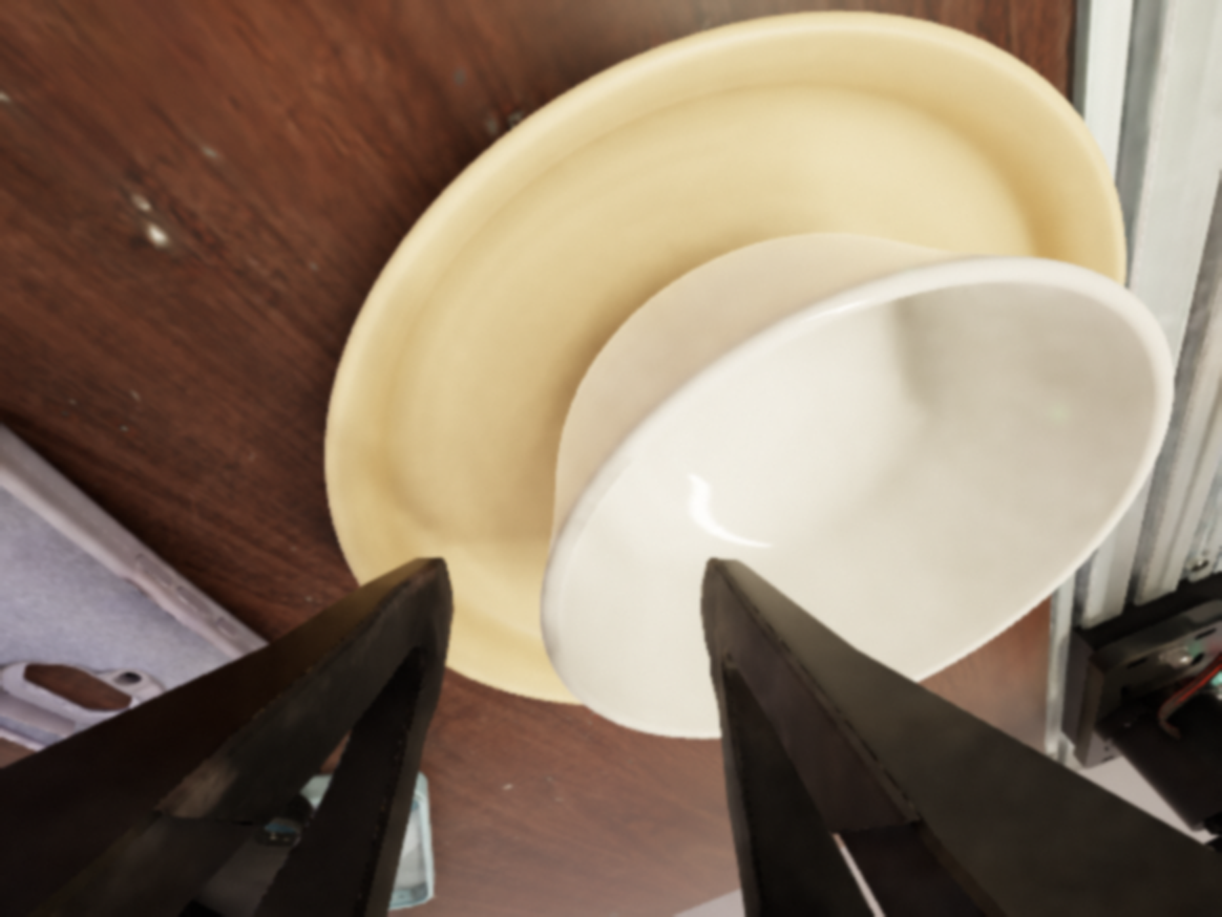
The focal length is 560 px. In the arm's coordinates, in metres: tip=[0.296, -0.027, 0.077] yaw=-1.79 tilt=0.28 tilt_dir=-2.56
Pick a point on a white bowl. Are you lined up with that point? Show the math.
White bowl: at (907, 434)
Where the gripper would land: (570, 544)
Offset right in the image ≈ 0.095 m
Offset up in the image ≈ -0.007 m, ignoring height (the point only appears above the landing spot because of the viewpoint)
Image right, in the arm's axes = (cos(yaw), sin(yaw)) = (cos(-1.79), sin(-1.79)) = (-0.217, -0.976)
Image up, in the arm's axes = (-sin(yaw), cos(yaw)) = (0.976, -0.217)
Move = offset right × image right + offset up × image up = 0.095 × (-0.217, -0.976) + (-0.007) × (0.976, -0.217) = (-0.027, -0.091) m
Goal = tip + move = (0.296, -0.027) + (-0.027, -0.091) = (0.269, -0.118) m
Length of the move = √((-0.027)² + (-0.091)²) = 0.095 m
Lined up (within 0.02 m)? 0.095 ≥ 0.02, so no
